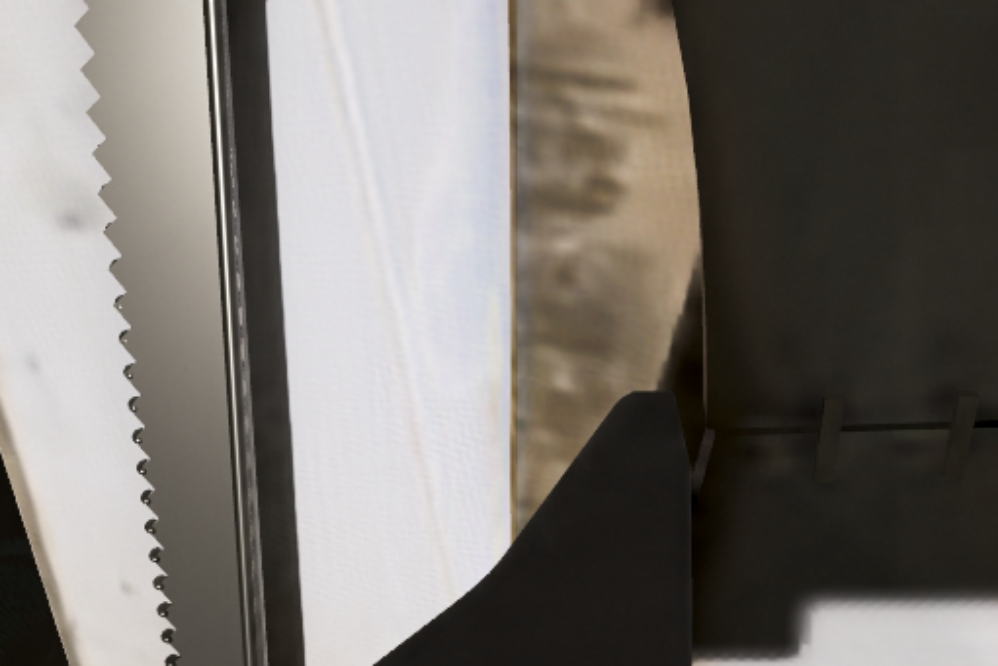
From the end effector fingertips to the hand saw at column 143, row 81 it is 9.4 cm.
